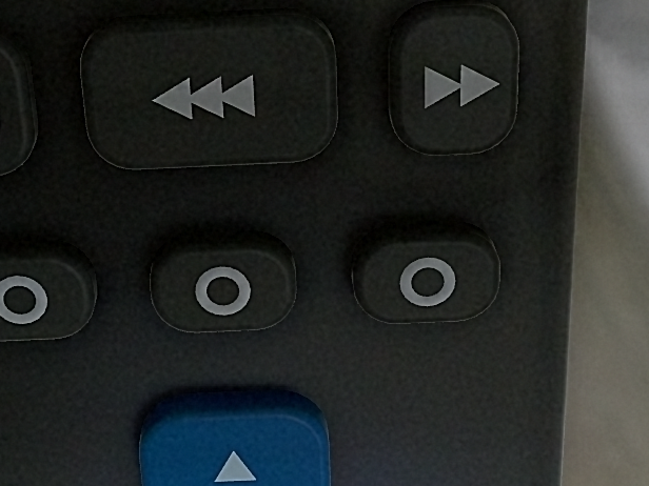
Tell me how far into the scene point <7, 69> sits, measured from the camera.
about 61mm
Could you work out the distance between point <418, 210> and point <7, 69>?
about 23mm
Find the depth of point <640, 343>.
about 96mm
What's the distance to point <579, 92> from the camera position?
about 67mm
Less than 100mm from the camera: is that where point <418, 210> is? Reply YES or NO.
YES
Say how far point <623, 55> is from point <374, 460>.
about 33mm
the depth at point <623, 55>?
about 86mm
